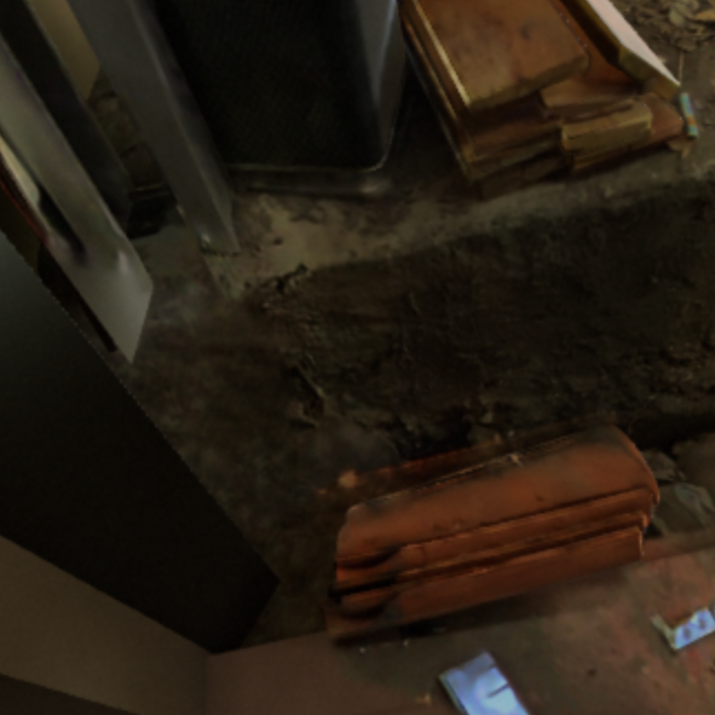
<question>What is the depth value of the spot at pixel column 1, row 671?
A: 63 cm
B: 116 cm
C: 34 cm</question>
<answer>C</answer>
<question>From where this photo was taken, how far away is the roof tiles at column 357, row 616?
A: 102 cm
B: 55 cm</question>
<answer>B</answer>
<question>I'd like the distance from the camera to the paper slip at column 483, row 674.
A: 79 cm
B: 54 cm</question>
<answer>B</answer>
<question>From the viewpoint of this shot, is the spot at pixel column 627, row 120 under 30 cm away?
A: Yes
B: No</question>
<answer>B</answer>
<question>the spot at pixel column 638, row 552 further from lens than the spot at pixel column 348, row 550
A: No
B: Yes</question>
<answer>A</answer>
